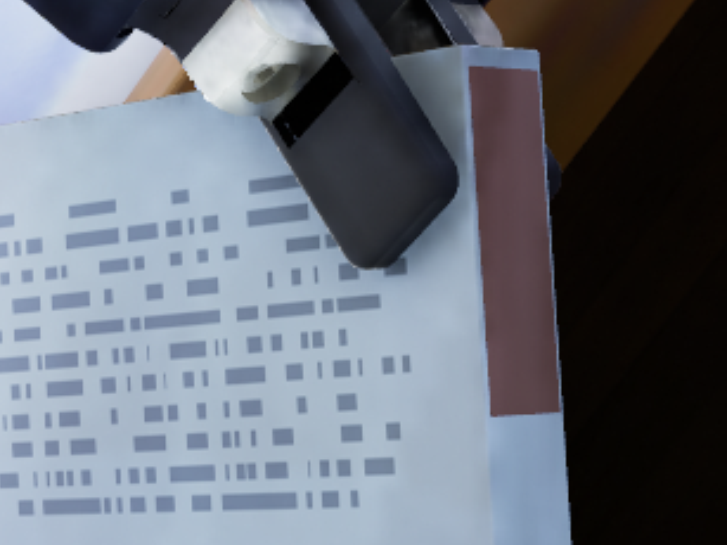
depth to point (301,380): 43 cm
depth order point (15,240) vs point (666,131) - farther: point (666,131)
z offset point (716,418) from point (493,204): 100 cm
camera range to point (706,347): 143 cm
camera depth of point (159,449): 45 cm
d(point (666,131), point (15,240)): 106 cm
